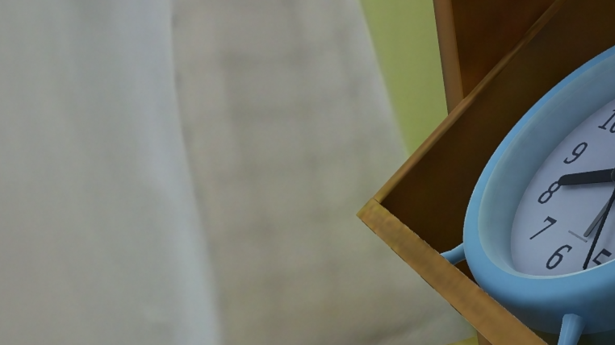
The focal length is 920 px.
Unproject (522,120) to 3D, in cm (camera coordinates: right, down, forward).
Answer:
(5.8, -1.4, 24.6)

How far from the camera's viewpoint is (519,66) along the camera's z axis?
26.7 centimetres

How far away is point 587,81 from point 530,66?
0.03m

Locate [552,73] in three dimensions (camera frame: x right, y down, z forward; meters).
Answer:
(0.073, -0.029, 0.270)

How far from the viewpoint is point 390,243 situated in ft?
0.80

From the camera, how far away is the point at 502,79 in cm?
26.6

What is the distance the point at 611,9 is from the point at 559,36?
18mm

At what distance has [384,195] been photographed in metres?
0.27

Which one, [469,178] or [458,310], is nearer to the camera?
[458,310]

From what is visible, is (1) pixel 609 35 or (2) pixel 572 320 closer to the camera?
(2) pixel 572 320

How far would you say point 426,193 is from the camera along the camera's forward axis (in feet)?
0.88

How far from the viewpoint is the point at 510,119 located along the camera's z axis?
270 mm

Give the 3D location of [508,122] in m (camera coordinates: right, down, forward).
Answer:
(0.060, -0.015, 0.270)

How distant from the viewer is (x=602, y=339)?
0.19 meters

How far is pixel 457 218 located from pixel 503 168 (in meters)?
0.04

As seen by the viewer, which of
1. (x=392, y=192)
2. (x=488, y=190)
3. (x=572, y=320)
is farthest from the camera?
(x=392, y=192)

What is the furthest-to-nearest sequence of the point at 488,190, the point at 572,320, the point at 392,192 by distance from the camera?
the point at 392,192 → the point at 488,190 → the point at 572,320

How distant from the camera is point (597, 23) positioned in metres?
0.27

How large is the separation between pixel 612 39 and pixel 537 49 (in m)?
0.03

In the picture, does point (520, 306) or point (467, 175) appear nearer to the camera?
point (520, 306)

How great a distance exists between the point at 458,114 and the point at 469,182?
0.068 feet

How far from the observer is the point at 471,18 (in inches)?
10.45

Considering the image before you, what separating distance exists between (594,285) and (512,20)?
0.362ft
